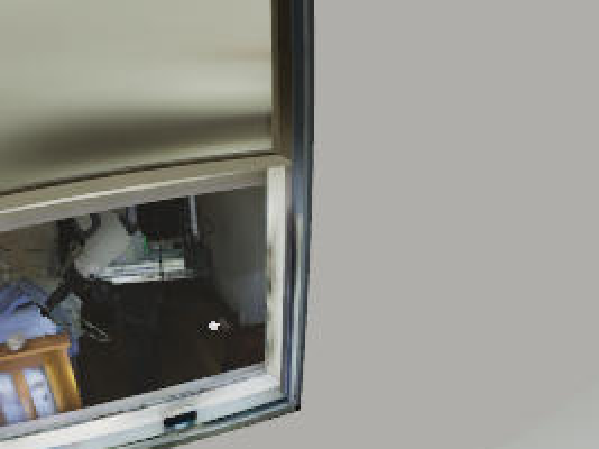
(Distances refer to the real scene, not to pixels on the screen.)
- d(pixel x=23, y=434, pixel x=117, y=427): 25.5 centimetres.
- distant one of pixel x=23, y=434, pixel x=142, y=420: Pixel x=142, y=420.
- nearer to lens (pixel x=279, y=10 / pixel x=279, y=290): Pixel x=279, y=10.
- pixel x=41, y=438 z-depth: 96.4 centimetres.
